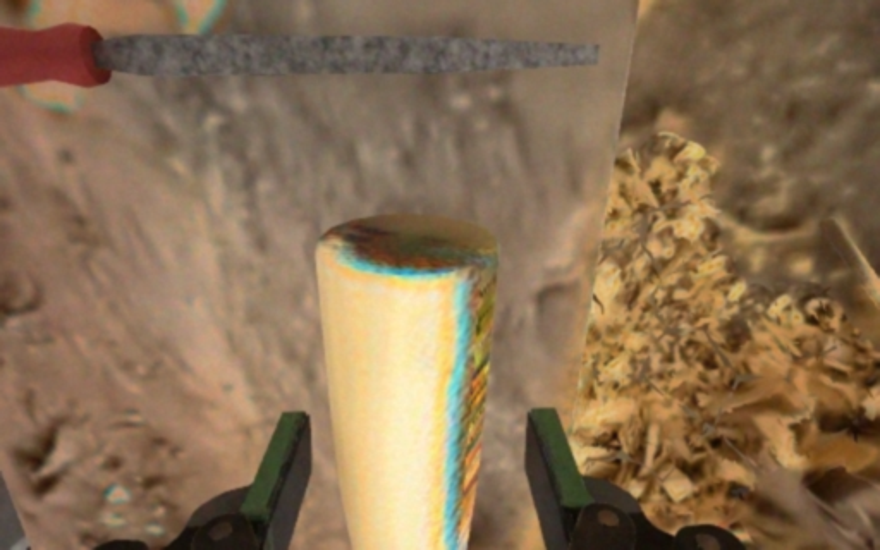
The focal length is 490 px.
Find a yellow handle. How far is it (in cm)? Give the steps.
Pixel: (384, 425)
Endpoints: (328, 381), (487, 381)
Apparent size = 487 - 328 = 159 px
Real size ≈ 4.4 cm
Distance from the camera = focal length × real size / apparent size = 490 × 4.4 / 159 = 13.6 cm
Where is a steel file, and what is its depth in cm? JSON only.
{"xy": [171, 55], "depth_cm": 12.9}
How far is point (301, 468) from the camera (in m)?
0.138
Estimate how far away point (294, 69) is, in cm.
13.2
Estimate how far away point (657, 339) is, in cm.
35.2
